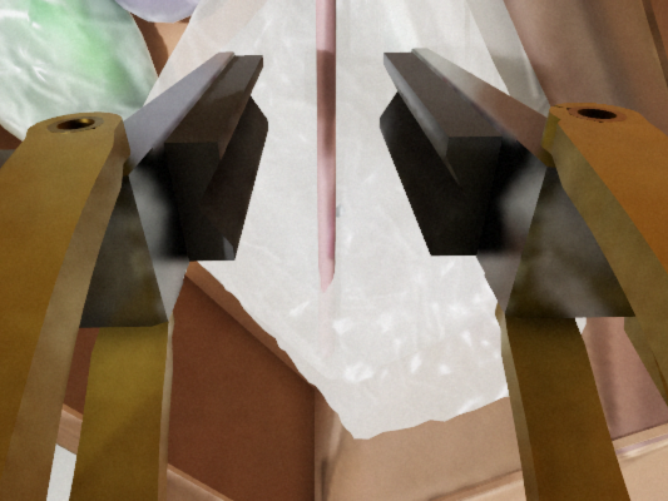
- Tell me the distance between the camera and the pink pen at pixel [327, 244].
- Approx. 7.7 inches.
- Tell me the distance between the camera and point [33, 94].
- Approx. 6.1 inches.
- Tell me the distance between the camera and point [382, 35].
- Approx. 6.1 inches.
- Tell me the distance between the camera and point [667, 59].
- Approx. 3.5 inches.
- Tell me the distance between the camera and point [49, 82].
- Approx. 6.0 inches.
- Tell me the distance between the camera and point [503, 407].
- Approx. 8.0 inches.
